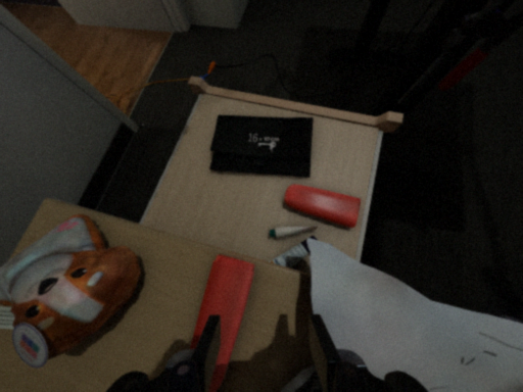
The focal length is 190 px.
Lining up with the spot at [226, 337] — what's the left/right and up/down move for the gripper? 35 millimetres to the left; 40 millimetres down.
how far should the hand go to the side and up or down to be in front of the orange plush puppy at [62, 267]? 180 millimetres to the left; 25 millimetres up.
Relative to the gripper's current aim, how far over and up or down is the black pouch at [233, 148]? 50 millimetres to the left; 171 millimetres up.
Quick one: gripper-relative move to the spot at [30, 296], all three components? 190 millimetres to the left; 8 millimetres up; 21 millimetres forward.
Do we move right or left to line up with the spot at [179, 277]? Left.
